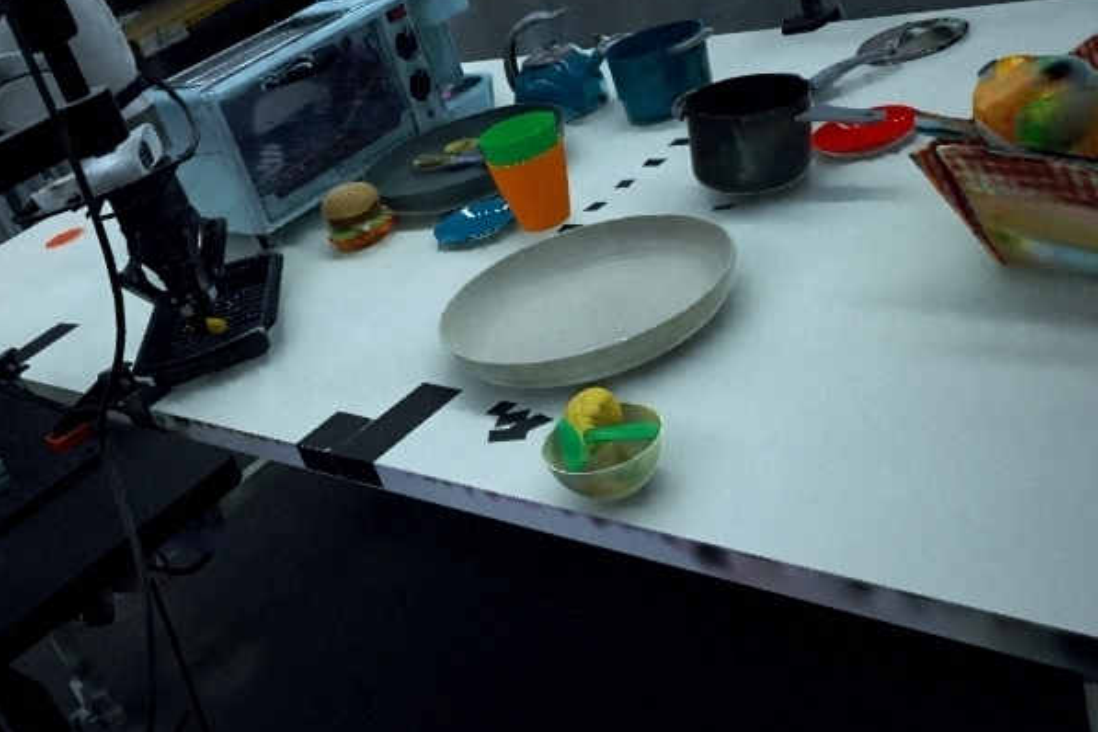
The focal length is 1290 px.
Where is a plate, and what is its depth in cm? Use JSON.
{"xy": [569, 320], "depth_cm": 108.5}
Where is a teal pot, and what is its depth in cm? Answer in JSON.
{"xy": [670, 63], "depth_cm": 142.3}
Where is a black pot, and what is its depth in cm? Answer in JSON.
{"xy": [749, 157], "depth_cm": 114.7}
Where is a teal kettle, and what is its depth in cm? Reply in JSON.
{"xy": [561, 89], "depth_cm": 155.8}
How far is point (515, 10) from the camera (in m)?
2.28
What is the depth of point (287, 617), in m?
2.26
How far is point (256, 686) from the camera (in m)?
2.12
